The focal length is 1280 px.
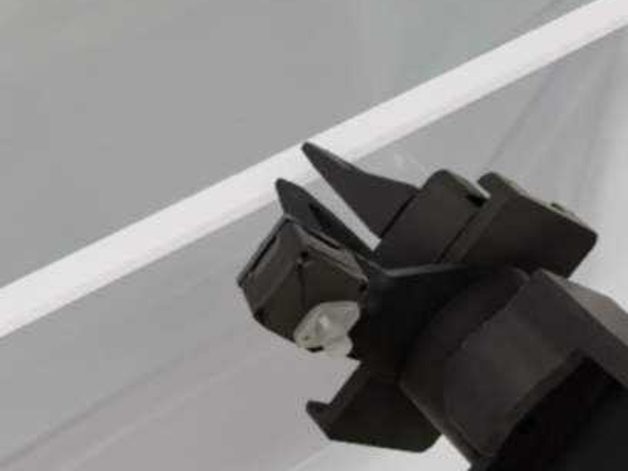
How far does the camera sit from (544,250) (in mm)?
425

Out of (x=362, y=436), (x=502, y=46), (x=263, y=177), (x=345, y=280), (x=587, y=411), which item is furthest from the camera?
(x=502, y=46)

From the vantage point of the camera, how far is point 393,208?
0.416 metres

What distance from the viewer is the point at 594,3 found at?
561 mm

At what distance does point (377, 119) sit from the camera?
20.21 inches

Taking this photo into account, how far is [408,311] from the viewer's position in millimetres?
393

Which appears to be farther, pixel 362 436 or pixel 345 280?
pixel 362 436

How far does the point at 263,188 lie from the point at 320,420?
0.108m

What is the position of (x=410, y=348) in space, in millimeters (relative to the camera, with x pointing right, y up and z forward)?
(31, -36, 407)

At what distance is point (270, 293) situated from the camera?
0.345m

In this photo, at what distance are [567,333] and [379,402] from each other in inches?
2.99

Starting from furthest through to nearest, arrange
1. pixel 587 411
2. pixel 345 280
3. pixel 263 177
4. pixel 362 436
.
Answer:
pixel 263 177
pixel 362 436
pixel 587 411
pixel 345 280

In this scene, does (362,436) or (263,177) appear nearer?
(362,436)

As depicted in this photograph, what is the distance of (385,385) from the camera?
419 mm

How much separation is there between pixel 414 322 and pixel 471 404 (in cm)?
3.3

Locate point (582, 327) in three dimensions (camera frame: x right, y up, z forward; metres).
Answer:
(0.078, -0.027, 0.373)

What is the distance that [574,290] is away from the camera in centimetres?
39.5

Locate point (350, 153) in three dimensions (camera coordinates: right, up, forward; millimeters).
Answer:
(14, 32, 502)

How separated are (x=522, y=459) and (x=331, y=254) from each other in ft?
0.313

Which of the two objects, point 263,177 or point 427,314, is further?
point 263,177

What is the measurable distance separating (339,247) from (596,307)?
0.086 m

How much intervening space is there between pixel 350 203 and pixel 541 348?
91 millimetres

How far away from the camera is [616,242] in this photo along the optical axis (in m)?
0.726
